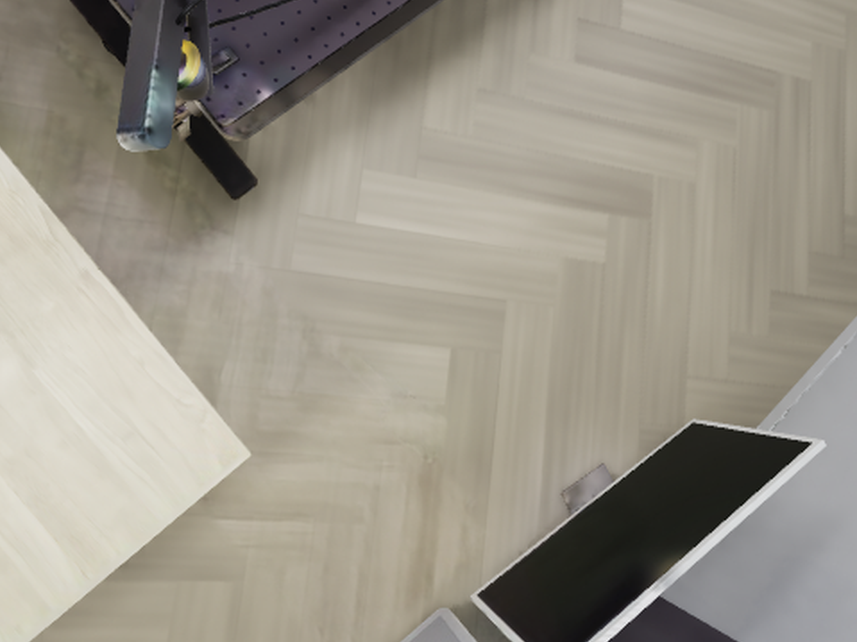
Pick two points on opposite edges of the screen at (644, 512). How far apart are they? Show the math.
True span ≈ 70.9 cm
Opposite edges: (507, 636), (740, 427)
Apparent span = √((740 − 507)² + (636 − 427)²) = 313 px
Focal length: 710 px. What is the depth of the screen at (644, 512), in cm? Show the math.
Distance = focal length × true span ÷ apparent span = 710 × 70.9 ÷ 313 = 160.8 cm
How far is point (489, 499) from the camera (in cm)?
178.5
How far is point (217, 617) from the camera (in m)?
1.559
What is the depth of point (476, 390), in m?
1.815
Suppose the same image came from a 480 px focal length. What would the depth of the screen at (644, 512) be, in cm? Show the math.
Distance = focal length × true span ÷ apparent span = 480 × 70.9 ÷ 313 = 108.7 cm
